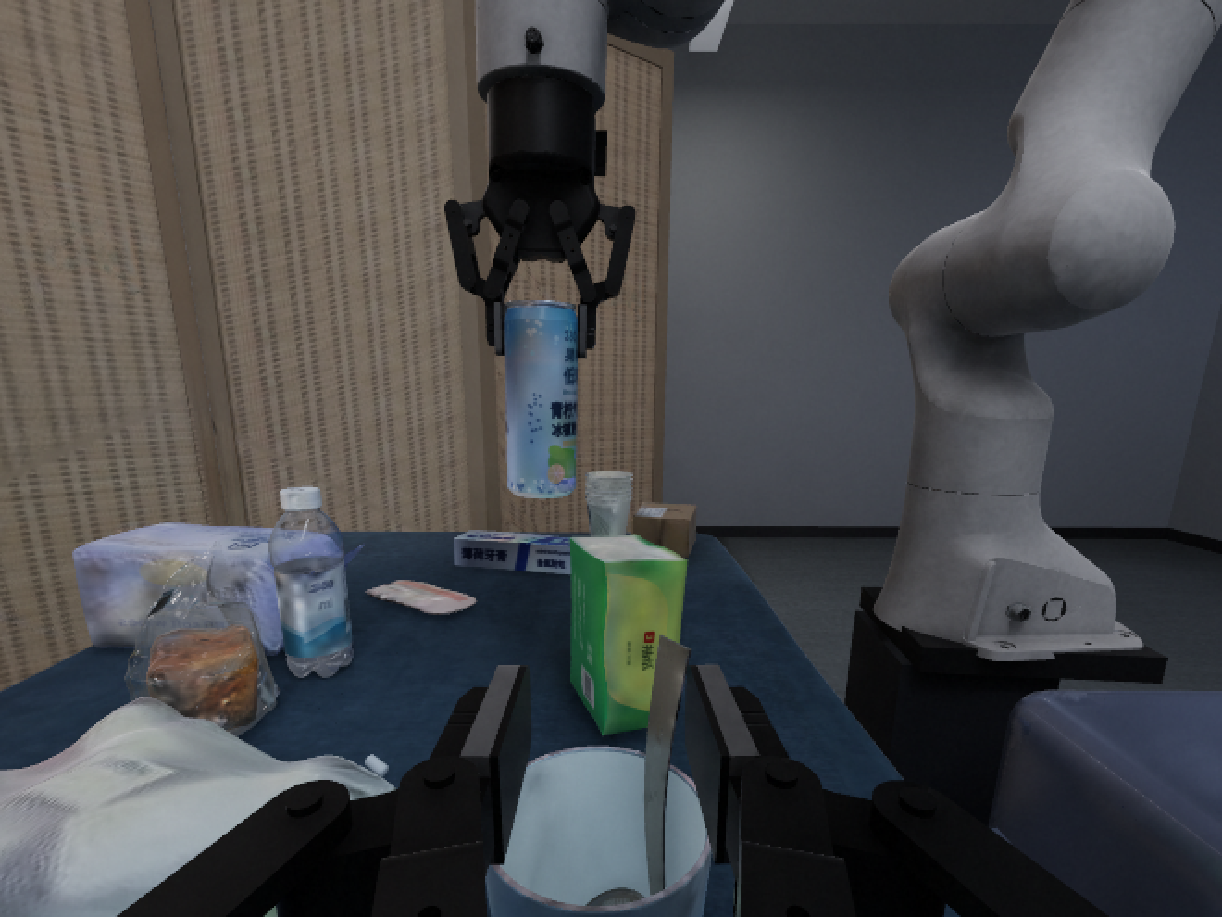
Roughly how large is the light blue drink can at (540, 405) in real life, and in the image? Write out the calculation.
Real size ~ 14.3 cm
Edge pixels: (540, 300), (540, 498)
Size in the image = 498 - 300 = 198 px
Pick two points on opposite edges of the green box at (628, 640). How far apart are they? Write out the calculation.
Real size ~ 15.5 cm
Edge pixels: (628, 535), (628, 731)
Size in the image = 731 - 535 = 196 px
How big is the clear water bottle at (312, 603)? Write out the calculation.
Real size ~ 14.3 cm
Edge pixels: (302, 511), (321, 675)
Size in the image = sqrt((321 - 302)**2 + (675 - 511)**2) = 165 px
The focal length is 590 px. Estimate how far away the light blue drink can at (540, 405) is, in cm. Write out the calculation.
Distance = focal length * real size / size in the image = 590 * 14.3 / 198 = 42.6 cm
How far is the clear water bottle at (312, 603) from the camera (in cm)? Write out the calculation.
Distance = focal length * real size / size in the image = 590 * 14.3 / 165 = 51.1 cm
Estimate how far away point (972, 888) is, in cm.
7.2
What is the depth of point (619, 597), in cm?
40.7
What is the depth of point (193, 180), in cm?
101.5
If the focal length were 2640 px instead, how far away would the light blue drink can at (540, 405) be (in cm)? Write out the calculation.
Distance = focal length * real size / size in the image = 2640 * 14.3 / 198 = 190.7 cm
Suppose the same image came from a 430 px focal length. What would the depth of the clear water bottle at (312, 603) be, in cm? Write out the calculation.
Distance = focal length * real size / size in the image = 430 * 14.3 / 165 = 37.3 cm
